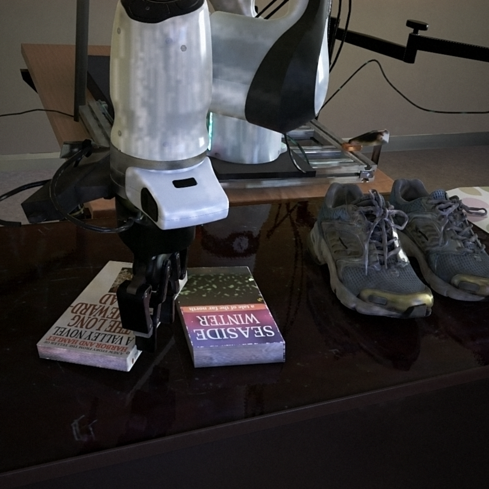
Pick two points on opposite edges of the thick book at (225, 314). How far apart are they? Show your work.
Physical size ≈ 10.7 cm
Opposite edges: (179, 318), (270, 312)
Size in the image = sqrt((270 - 179)^2 + (318 - 312)^2) = 91 px
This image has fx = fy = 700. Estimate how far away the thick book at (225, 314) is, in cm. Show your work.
Distance from the camera = focal length * physical size / size in the image = 700 * 10.7 / 91 = 82.3 cm
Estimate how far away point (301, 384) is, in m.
0.760
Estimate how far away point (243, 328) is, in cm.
79.2
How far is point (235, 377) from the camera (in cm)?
75.7
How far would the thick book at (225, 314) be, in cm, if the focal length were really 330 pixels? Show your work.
Distance from the camera = focal length * physical size / size in the image = 330 * 10.7 / 91 = 38.8 cm
